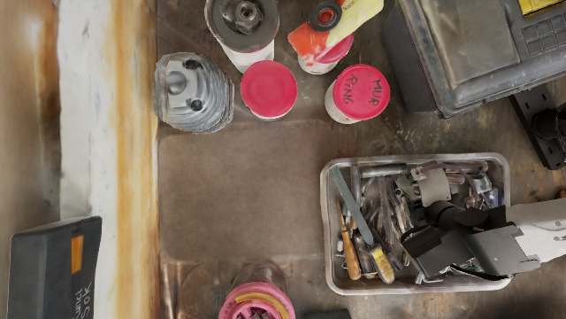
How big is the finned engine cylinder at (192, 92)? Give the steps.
True span ≈ 14.5 cm
Edge pixels: (152, 91), (234, 95)
Span in the image = √((234 − 152)² + (95 − 91)²) = 82 px
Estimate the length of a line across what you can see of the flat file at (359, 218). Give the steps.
True span ≈ 27.2 cm
Edge pixels: (333, 166), (391, 282)
Span in the image = √((391 − 333)² + (282 − 166)²) = 130 px
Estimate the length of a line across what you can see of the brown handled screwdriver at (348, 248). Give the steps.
True span ≈ 18.3 cm
Edge pixels: (335, 194), (356, 279)
Span in the image = √((356 − 335)² + (279 − 194)²) = 88 px
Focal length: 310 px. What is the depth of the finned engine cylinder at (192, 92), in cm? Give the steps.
Distance from the camera = focal length × true span / span in the image = 310 × 14.5 / 82 = 54.8 cm
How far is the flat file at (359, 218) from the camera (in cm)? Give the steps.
Distance from the camera = focal length × true span / span in the image = 310 × 27.2 / 130 = 64.9 cm
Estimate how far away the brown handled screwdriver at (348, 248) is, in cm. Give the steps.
Distance from the camera = focal length × true span / span in the image = 310 × 18.3 / 88 = 64.5 cm
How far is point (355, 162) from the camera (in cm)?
65.8
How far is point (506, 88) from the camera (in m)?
0.499
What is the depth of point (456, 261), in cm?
46.6
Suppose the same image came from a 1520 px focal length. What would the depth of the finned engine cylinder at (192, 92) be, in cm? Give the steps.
Distance from the camera = focal length × true span / span in the image = 1520 × 14.5 / 82 = 268.8 cm
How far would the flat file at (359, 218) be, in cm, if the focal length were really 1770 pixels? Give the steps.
Distance from the camera = focal length × true span / span in the image = 1770 × 27.2 / 130 = 370.3 cm
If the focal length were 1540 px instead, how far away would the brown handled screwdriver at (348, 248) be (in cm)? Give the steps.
Distance from the camera = focal length × true span / span in the image = 1540 × 18.3 / 88 = 320.2 cm
